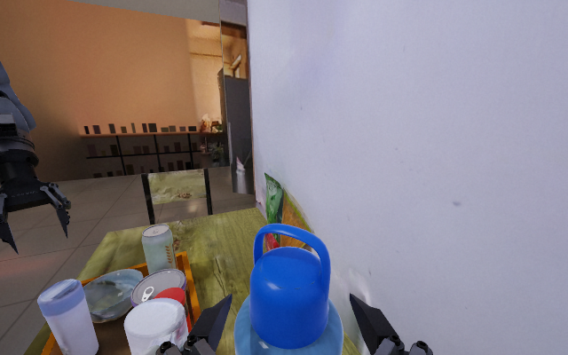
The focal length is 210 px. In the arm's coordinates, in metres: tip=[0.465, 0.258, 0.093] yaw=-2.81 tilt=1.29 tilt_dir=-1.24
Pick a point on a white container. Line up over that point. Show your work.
White container: at (74, 333)
Spot straight below the gripper: (289, 309)
Gap right in the picture ≈ -0.362 m
Gap up in the picture ≈ 0.108 m (as if seen from straight overhead; perspective puts the point's pixel below the landing spot)
Picture right, in the arm's axes = (cos(yaw), sin(yaw)) = (cos(-2.81), sin(-2.81)) = (-0.946, -0.326)
Picture up, in the arm's axes = (-sin(yaw), cos(yaw)) = (0.326, -0.946)
Move = gap right * picture right + gap up * picture up = -0.362 * (-0.946, -0.326) + 0.108 * (0.326, -0.946) = (0.378, 0.016) m
Goal = tip + move = (0.465, 0.258) + (0.378, 0.016) = (0.843, 0.274) m
Length of the move = sqrt(0.378^2 + 0.016^2) = 0.378 m
Already lined up (within 0.02 m)? 0.378 >= 0.02, so no
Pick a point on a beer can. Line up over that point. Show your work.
Beer can: at (155, 259)
Spot straight below the gripper: (289, 309)
Gap right in the picture ≈ -0.306 m
Gap up in the picture ≈ 0.260 m
Picture right, in the arm's axes = (cos(yaw), sin(yaw)) = (cos(-2.81), sin(-2.81)) = (-0.946, -0.326)
Picture up, in the arm's axes = (-sin(yaw), cos(yaw)) = (0.326, -0.946)
Move = gap right * picture right + gap up * picture up = -0.306 * (-0.946, -0.326) + 0.260 * (0.326, -0.946) = (0.374, -0.146) m
Goal = tip + move = (0.465, 0.258) + (0.374, -0.146) = (0.839, 0.112) m
Length of the move = sqrt(0.374^2 + (-0.146)^2) = 0.401 m
Already lined up (within 0.02 m)? 0.401 >= 0.02, so no
